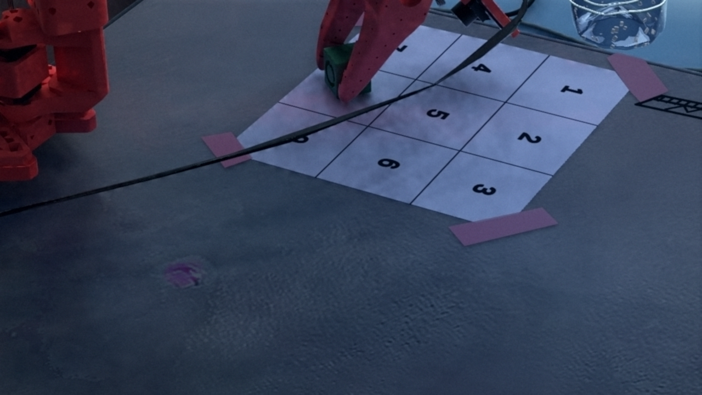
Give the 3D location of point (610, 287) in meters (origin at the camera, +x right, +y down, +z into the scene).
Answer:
(0.131, 0.045, 1.022)

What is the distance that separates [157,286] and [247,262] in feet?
0.160

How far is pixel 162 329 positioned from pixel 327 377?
3.60 inches

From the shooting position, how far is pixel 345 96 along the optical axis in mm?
1168

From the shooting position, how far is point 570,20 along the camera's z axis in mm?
1340

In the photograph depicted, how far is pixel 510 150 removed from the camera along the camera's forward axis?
1.131 metres

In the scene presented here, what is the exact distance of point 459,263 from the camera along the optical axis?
1.042 meters

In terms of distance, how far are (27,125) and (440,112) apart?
23.7 centimetres

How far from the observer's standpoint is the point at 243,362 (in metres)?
0.977

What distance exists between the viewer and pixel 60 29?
1.068 meters

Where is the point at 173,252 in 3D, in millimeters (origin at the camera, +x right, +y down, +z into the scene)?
(-93, 29, 1057)

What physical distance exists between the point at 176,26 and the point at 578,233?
1.081 ft

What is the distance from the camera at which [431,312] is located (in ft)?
3.306

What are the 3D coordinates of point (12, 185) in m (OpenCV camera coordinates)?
(-0.186, -0.007, 1.114)

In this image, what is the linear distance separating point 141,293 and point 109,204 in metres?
0.086

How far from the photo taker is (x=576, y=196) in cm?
109.1

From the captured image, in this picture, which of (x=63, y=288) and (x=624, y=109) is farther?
(x=624, y=109)

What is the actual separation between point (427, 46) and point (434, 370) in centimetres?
31.6

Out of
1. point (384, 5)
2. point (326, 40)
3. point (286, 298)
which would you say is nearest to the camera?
point (286, 298)

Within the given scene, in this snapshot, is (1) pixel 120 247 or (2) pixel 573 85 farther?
(2) pixel 573 85

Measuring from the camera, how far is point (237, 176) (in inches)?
43.93

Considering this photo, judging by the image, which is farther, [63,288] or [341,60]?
[341,60]

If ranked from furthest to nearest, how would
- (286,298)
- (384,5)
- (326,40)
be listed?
(326,40), (384,5), (286,298)
